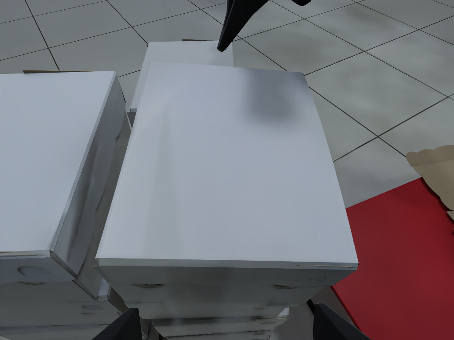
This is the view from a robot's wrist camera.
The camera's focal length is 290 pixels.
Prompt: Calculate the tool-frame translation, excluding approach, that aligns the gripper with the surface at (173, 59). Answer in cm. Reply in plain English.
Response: The in-plane displacement from the gripper axis to the surface at (173, 59) amounts to 6.0 centimeters to the left and 10.1 centimeters up.

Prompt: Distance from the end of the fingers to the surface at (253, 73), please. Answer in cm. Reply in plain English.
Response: Close to 15.8 centimeters.

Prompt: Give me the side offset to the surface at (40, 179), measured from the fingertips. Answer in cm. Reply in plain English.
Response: That's 9.4 centimeters to the left.

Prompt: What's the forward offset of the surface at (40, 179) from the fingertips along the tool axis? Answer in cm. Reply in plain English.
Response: 6.0 centimeters forward.

